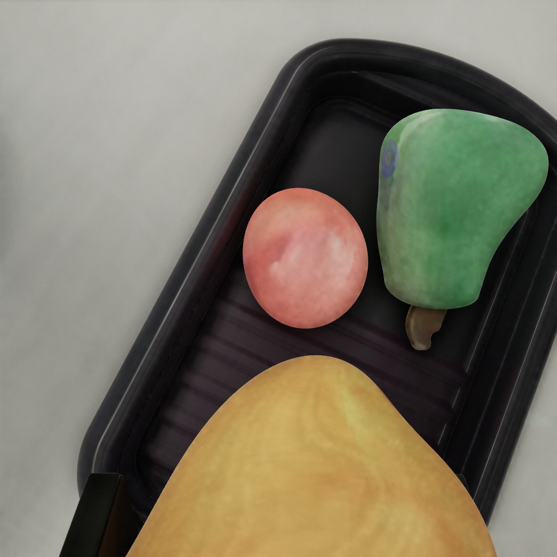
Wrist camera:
Tell me the distance between the spot at (402, 526) and the red toy near (290, 226). Answer: The direct distance between the spot at (402, 526) and the red toy near (290, 226) works out to 13.1 centimeters.
So how far away from us is the green pear near (451, 184) in this picture? Answer: The distance between the camera and the green pear near (451, 184) comes out to 17.8 centimeters.
How far away does the red toy near (290, 226) sit from the point where this was shot? Answer: The red toy near (290, 226) sits 18.4 centimeters from the camera.
How long would a straight line from the spot at (475, 491) to the green pear near (451, 184) be? Answer: The green pear near (451, 184) lies at a distance from the spot at (475, 491) of about 11.6 centimeters.
The spot at (153, 524) — depth? Answer: The distance between the camera and the spot at (153, 524) comes out to 7.9 centimeters.
Can you tell how far the spot at (475, 491) is from the camera? Answer: The depth of the spot at (475, 491) is 18.4 centimeters.
Find the depth of the spot at (36, 278). Answer: The distance between the lens and the spot at (36, 278) is 22.5 centimeters.
